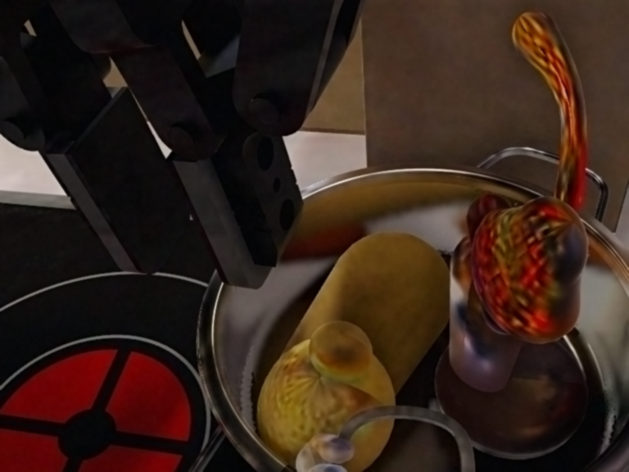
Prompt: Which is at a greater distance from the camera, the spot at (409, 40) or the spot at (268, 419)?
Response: the spot at (409, 40)

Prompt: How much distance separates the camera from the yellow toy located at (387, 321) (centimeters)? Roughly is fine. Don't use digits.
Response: seventeen centimetres

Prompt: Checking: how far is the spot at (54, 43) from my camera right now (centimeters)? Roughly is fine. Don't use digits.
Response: fifteen centimetres

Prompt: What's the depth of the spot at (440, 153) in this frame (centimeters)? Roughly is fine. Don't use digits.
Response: twenty-two centimetres

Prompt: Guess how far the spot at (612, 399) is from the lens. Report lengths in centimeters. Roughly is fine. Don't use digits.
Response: seventeen centimetres

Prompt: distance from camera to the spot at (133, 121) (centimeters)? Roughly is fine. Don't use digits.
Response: sixteen centimetres

